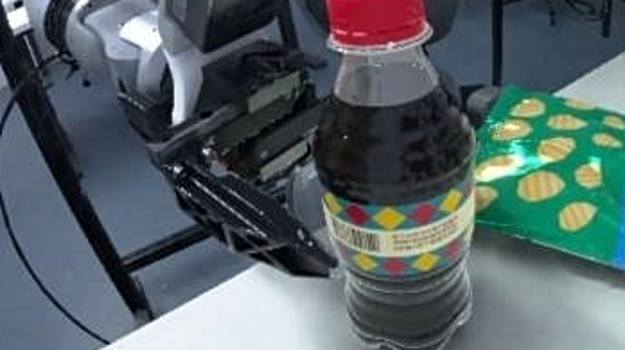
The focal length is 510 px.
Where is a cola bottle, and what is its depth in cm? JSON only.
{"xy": [372, 189], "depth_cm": 15.3}
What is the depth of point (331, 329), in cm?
23.8
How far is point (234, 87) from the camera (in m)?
0.197
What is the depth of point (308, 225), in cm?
52.6
